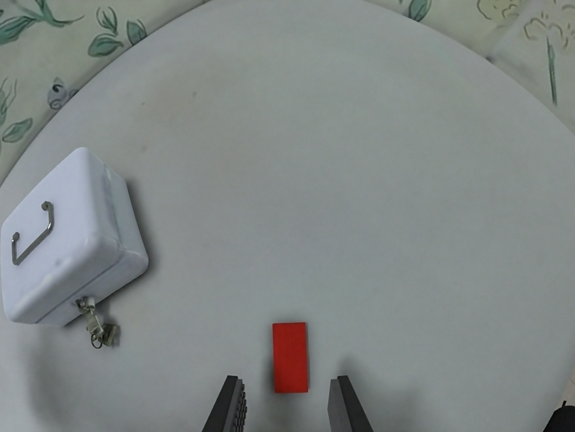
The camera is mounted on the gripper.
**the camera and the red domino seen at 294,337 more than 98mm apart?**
Yes

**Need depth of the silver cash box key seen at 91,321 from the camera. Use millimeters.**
Approximately 132mm

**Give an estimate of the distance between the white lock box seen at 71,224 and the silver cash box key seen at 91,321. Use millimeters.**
Approximately 73mm

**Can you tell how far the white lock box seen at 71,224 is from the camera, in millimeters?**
Approximately 110mm

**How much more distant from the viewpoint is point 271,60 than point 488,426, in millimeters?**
Approximately 137mm

